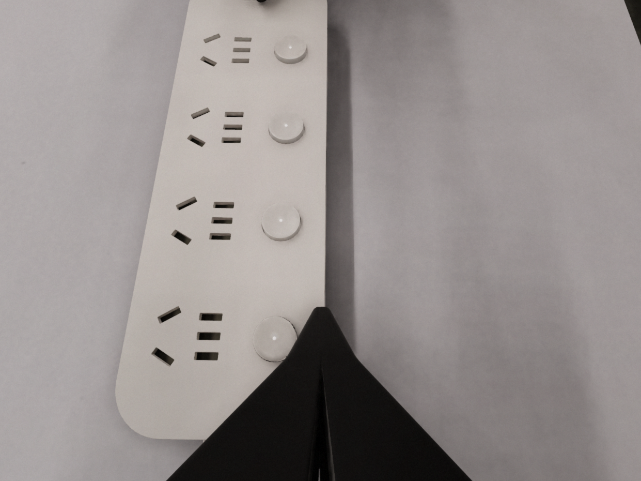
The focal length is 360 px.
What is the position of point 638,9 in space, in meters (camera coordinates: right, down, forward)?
(0.970, -0.704, 1.112)

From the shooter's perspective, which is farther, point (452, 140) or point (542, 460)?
point (452, 140)

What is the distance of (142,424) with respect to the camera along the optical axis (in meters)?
0.11

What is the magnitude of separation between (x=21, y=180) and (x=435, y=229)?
20.1 centimetres

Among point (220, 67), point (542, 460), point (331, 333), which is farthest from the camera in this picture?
point (220, 67)

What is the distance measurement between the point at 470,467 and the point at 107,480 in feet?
0.44

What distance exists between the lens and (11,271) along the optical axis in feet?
0.53

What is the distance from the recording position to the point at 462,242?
166 millimetres

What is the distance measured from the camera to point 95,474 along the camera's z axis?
134 mm

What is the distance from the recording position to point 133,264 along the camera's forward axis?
0.16m

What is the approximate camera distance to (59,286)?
158mm

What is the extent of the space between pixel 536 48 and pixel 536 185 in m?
0.09

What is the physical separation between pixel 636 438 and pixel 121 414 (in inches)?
7.32

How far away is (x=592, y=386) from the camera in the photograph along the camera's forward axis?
14.5cm

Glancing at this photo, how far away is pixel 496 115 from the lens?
0.19m

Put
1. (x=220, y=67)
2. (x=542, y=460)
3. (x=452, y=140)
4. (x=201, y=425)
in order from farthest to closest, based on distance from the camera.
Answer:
(x=452, y=140), (x=220, y=67), (x=542, y=460), (x=201, y=425)

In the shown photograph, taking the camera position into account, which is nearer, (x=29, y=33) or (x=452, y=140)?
(x=452, y=140)

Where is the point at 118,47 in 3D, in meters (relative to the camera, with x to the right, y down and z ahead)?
(-0.115, -0.110, 0.205)

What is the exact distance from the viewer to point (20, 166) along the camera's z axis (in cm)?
17.8

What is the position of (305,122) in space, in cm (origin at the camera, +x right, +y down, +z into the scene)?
(-0.6, -4.9, 15.1)

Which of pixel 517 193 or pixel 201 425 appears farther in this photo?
pixel 517 193

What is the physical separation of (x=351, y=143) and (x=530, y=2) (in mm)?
149

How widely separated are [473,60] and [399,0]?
2.37 inches
